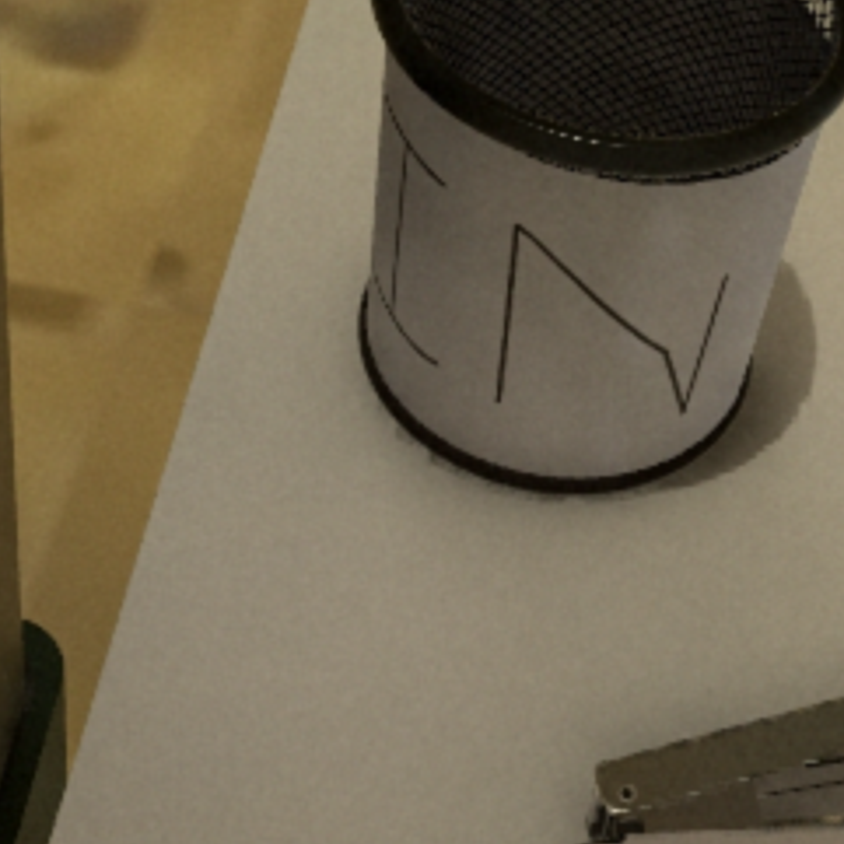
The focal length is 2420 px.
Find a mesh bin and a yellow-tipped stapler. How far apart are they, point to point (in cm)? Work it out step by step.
Mesh bin: at (635, 197), depth ~ 41.9 cm
Yellow-tipped stapler: at (810, 768), depth ~ 42.3 cm
Offset across the image ~ 10.4 cm
Depth offset = 42.3 - 41.9 = 0.4 cm
Distance = sqrt(offset across the image**2 + depth offset**2) = sqrt(10.4**2 + 0.4**2) = 10.4 cm
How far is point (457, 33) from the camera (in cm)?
48.5
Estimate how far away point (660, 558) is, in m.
0.471
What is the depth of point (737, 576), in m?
0.470
